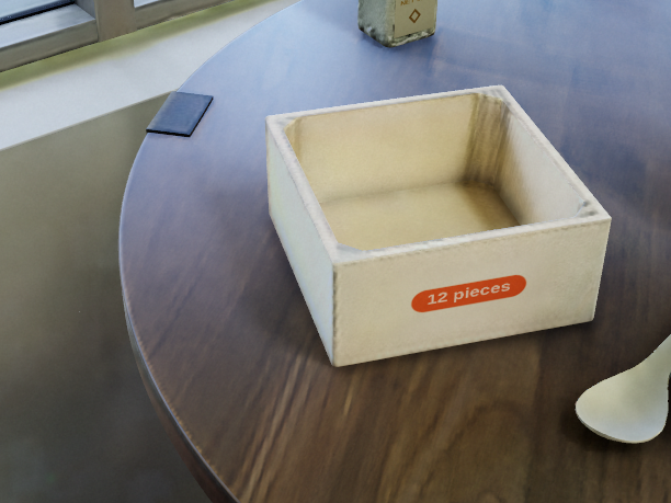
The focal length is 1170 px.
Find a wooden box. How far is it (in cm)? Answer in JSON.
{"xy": [408, 262], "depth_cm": 51.3}
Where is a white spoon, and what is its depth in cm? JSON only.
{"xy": [603, 409], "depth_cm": 51.5}
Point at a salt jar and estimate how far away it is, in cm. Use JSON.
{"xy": [389, 18], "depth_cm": 78.2}
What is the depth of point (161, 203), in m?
0.649
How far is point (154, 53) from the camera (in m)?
1.224
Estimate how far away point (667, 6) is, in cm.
85.4
